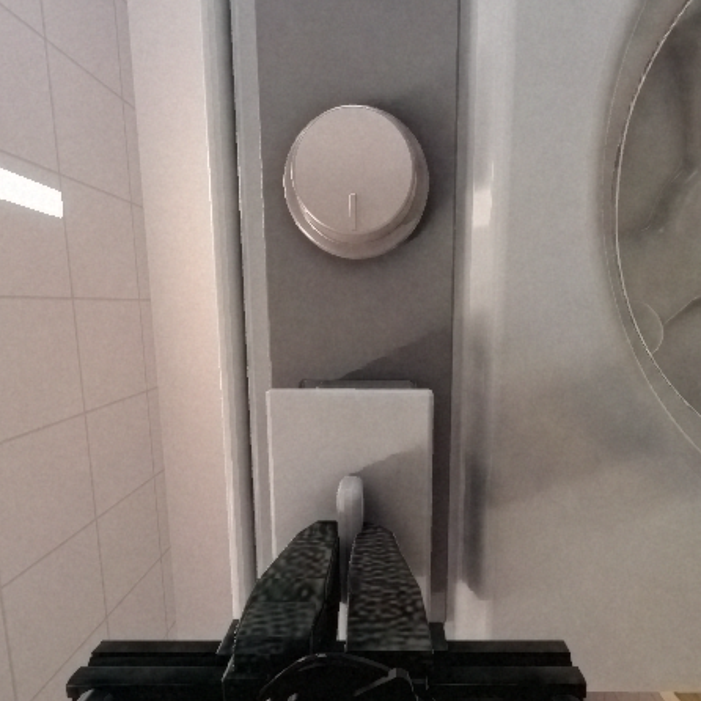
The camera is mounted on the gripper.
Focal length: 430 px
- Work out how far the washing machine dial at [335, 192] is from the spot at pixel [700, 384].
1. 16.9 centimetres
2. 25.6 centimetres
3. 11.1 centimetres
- 2. 25.6 centimetres
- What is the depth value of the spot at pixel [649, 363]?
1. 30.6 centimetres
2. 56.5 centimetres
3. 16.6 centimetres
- 3. 16.6 centimetres
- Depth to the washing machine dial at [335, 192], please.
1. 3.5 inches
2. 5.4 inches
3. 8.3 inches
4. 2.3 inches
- 2. 5.4 inches
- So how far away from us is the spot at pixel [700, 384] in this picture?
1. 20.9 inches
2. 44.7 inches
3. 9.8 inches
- 3. 9.8 inches
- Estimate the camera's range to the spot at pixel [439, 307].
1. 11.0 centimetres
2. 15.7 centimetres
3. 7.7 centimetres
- 2. 15.7 centimetres
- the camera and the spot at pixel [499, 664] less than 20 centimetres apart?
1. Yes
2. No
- 1. Yes
